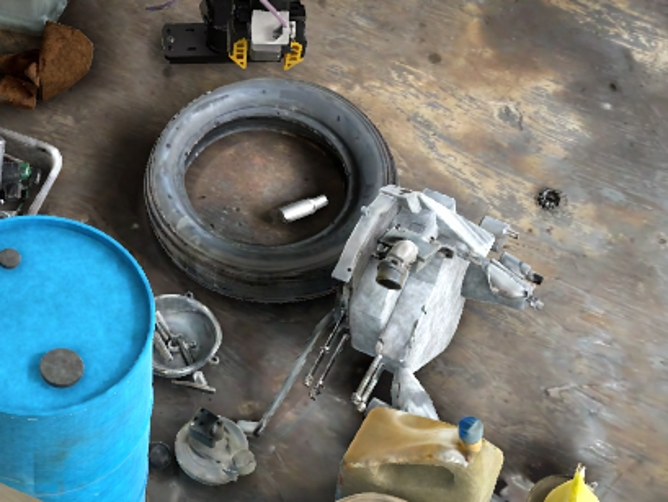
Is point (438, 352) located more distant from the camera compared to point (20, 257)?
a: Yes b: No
a
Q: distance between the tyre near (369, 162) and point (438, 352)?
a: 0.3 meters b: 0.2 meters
a
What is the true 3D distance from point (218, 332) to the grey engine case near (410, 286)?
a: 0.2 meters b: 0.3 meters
b
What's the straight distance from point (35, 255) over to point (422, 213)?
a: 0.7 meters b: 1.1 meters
a
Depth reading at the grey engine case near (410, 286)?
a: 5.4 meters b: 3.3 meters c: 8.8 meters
b
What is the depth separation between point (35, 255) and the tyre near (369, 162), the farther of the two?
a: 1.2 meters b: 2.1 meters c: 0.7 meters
c
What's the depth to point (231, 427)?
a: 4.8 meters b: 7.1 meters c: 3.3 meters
c
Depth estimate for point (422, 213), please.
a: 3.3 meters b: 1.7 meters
a
